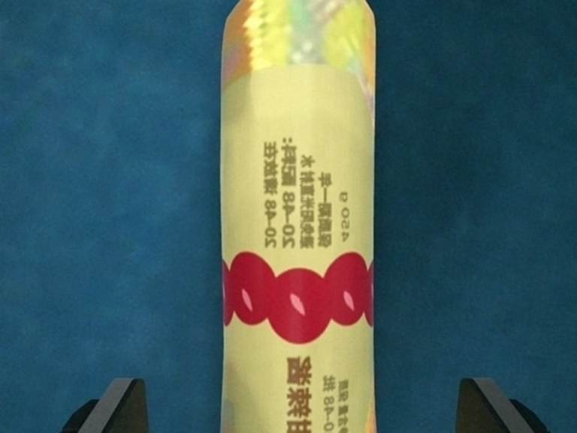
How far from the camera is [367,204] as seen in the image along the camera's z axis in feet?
0.53

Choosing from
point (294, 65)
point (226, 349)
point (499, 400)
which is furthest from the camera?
point (226, 349)

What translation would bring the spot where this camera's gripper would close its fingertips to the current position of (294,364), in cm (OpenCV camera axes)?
(-0.2, 0.2, 2.9)

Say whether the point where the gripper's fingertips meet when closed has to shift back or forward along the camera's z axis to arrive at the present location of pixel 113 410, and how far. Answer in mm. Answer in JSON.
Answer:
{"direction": "back", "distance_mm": 23}

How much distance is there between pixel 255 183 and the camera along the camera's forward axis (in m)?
0.15

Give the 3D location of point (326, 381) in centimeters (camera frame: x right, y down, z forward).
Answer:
(1.4, 5.9, 15.1)

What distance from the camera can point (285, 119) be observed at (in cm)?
14.7

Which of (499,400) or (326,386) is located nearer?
(499,400)

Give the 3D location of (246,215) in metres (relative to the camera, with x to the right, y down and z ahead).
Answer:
(-0.015, 0.000, 0.154)

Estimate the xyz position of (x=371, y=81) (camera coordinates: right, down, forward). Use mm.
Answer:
(32, -52, 163)

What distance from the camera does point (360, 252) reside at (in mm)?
158

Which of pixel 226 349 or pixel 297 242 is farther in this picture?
pixel 226 349

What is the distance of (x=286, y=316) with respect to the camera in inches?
5.89

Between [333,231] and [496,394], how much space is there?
0.230 feet

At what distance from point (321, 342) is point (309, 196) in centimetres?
5.2

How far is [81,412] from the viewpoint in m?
0.10

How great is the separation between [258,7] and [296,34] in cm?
1.8

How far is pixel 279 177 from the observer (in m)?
0.15

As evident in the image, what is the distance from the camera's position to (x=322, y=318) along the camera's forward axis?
0.15 metres

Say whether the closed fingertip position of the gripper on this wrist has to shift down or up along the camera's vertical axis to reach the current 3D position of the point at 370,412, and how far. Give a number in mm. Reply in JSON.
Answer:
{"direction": "down", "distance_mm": 27}

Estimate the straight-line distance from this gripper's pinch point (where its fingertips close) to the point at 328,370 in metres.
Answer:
0.03

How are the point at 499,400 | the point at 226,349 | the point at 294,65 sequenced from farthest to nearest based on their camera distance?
the point at 226,349 → the point at 294,65 → the point at 499,400

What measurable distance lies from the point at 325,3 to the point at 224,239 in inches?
3.70

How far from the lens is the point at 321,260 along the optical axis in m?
0.15

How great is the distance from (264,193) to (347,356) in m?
0.07

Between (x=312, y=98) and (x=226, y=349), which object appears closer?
(x=312, y=98)

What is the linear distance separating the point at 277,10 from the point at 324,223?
3.00 inches
